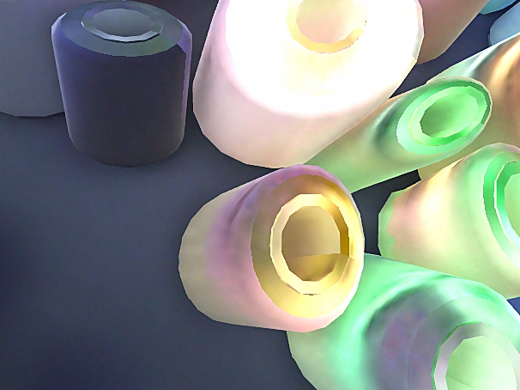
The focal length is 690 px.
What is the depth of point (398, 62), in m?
0.206
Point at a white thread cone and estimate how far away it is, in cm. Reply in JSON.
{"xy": [305, 14], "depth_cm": 22.1}
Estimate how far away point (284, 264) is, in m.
0.177
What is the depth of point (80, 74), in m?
0.197
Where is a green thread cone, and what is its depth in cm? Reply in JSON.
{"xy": [451, 116], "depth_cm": 22.1}
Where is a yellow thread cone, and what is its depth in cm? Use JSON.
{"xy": [281, 272], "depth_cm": 17.6}
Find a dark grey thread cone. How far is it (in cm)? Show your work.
Pixel: (126, 76)
Edges: (60, 83), (188, 83)
Apparent span = 188 - 60 = 128 px
Physical span ≈ 3.9 cm
Depth = focal length × physical span / apparent span = 690 × 3.9 / 128 = 21.0 cm
